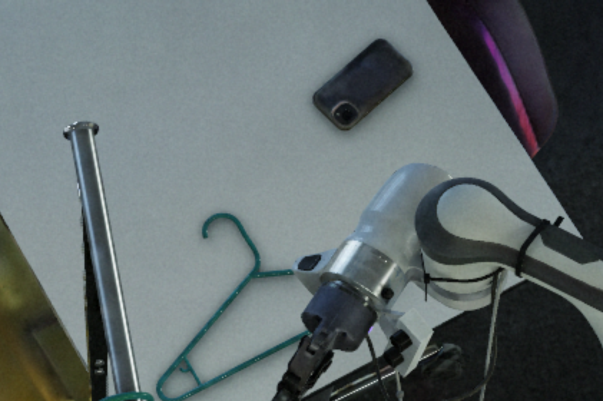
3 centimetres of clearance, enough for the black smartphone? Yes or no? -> No.
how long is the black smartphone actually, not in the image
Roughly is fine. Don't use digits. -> Sixteen centimetres.
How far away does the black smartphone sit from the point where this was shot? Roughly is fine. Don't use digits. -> Two hundred ninety-seven centimetres.
